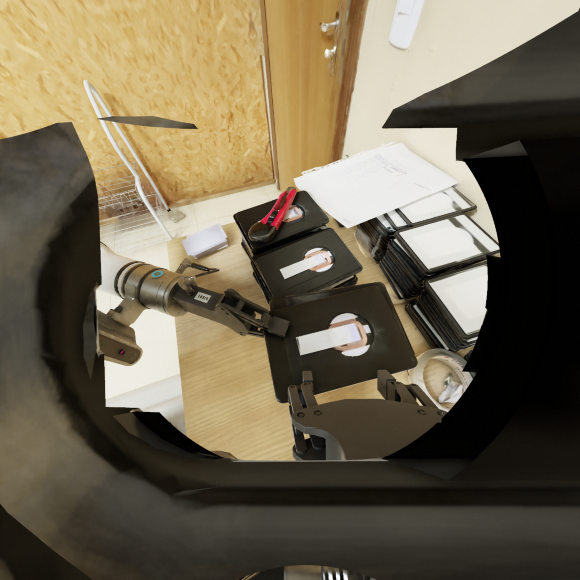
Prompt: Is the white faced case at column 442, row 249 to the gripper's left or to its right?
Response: right

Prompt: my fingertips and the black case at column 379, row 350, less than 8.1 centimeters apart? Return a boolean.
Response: true

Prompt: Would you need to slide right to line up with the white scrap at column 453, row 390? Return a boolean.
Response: true

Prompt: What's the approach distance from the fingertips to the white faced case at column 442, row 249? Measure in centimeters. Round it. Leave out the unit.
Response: 19

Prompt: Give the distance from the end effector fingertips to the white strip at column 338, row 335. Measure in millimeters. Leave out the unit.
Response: 58

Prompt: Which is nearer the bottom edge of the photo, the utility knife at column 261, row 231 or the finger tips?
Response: the finger tips

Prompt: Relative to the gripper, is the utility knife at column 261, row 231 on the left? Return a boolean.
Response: true

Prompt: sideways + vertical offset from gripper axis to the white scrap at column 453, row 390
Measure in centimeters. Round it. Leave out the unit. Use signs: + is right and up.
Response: (21, -9)

